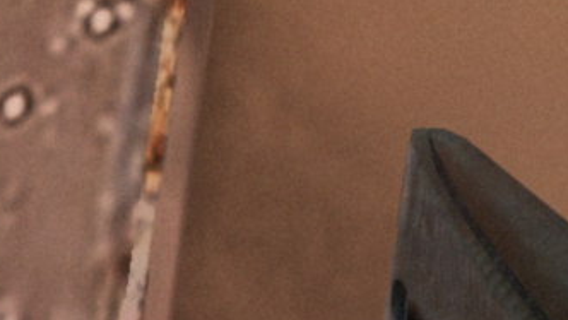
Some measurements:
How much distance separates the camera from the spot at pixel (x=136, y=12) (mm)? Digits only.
156

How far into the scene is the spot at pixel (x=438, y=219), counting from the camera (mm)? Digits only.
88

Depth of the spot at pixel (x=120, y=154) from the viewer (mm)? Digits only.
153

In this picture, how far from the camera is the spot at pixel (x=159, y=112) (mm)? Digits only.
156

